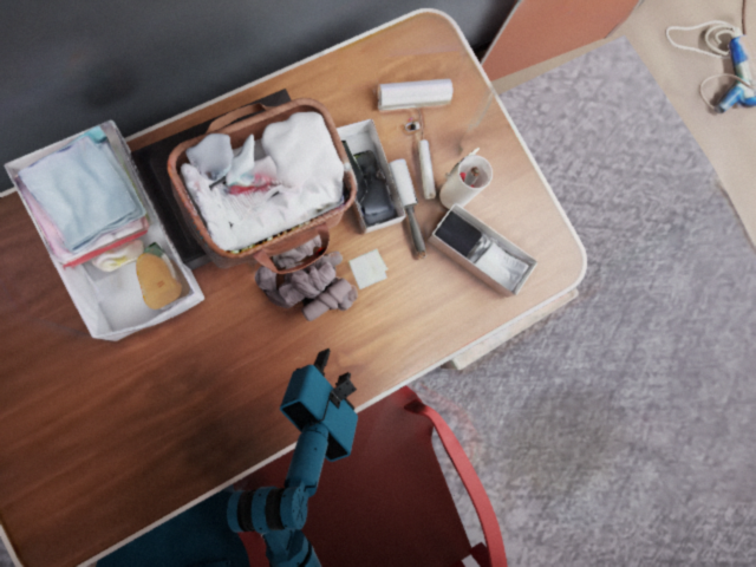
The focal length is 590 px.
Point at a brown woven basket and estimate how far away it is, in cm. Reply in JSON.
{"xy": [188, 212], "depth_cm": 99.7}
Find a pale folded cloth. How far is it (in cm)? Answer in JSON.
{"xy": [363, 268], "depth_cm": 128.2}
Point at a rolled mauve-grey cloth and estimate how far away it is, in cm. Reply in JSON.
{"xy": [311, 310], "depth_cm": 118.7}
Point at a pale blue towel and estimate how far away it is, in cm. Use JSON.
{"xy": [64, 182], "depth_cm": 108.2}
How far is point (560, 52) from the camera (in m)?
2.188
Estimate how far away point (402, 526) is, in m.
1.411
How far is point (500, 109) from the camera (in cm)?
137.7
